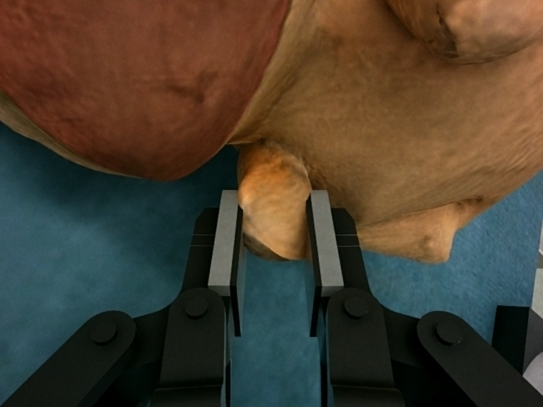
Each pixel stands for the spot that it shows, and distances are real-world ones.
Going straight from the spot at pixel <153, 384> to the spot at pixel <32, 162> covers 0.097 m.
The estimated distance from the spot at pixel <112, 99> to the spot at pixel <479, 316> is 0.307 m.
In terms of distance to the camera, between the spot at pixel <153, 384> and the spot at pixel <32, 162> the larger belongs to the spot at pixel <32, 162>.
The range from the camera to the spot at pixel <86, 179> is 0.159 m.
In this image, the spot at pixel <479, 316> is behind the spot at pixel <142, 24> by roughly 0.233 m.
